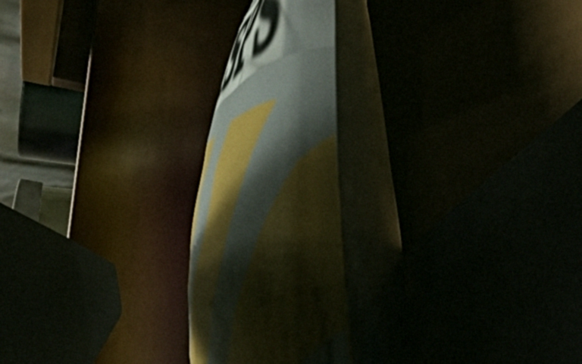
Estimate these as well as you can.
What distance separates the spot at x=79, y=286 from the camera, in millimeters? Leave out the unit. 73
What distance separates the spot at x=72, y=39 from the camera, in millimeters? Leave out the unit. 184
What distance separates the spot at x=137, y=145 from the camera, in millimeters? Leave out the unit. 166
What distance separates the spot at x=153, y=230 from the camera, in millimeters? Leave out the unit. 162
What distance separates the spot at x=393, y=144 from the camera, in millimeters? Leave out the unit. 128
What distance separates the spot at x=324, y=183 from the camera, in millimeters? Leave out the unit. 61
